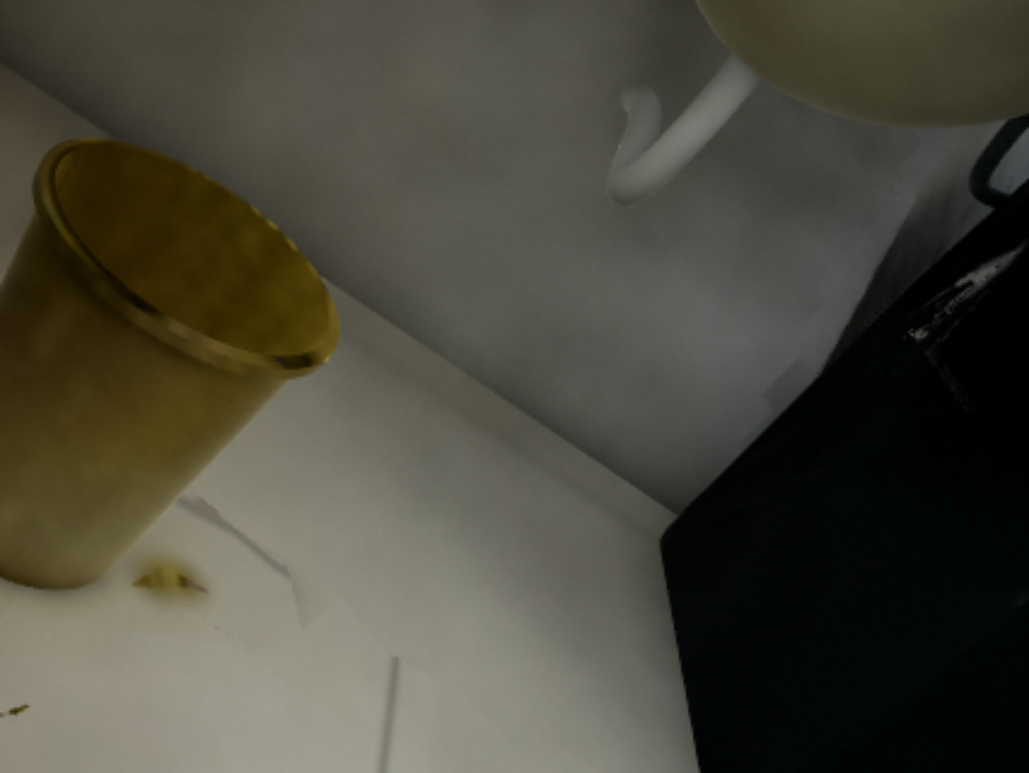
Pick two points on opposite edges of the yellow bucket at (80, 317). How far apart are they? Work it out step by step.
True size ≈ 20.4 cm
Opposite edges: (5, 275), (202, 473)
Apparent size = √((202 - 5)² + (473 - 275)²) = 279 px
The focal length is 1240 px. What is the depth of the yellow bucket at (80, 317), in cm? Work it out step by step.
Distance = focal length × true size / apparent size = 1240 × 20.4 / 279 = 90.7 cm
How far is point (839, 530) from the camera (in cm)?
140.8
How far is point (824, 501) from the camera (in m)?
1.466
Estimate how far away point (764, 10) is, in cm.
111.1
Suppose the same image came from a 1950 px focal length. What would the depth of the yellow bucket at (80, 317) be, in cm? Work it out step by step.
Distance = focal length × true size / apparent size = 1950 × 20.4 / 279 = 142.6 cm
